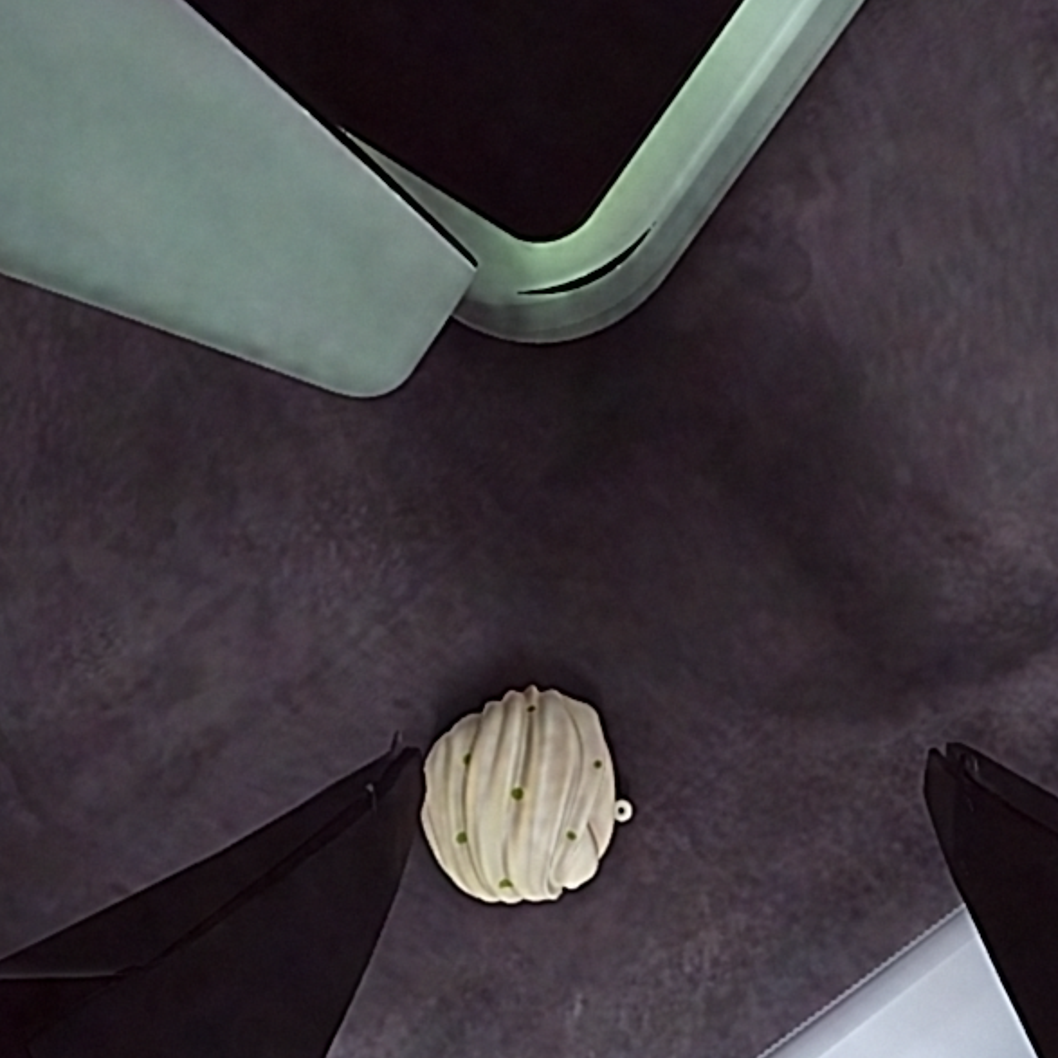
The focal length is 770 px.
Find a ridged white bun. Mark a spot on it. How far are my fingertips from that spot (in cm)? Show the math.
Where the fingertips would meet: at (671, 782), depth: about 12.7 cm
Ridged white bun: at (548, 819), depth: about 19.5 cm
Ahead = object depth - fingertip depth = 19.5 - 12.7 = 6.8 cm
Right of the fingertips: about -2.6 cm
Down from the fingertips: about 2.6 cm
Straight-line distance = sqrt(ahead^2 + right^2 + down^2) = sqrt(6.8^2 + (-2.6)^2 + 2.6^2) = 7.7 cm
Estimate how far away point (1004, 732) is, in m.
0.213
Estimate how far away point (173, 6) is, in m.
0.071
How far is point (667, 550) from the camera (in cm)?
23.2
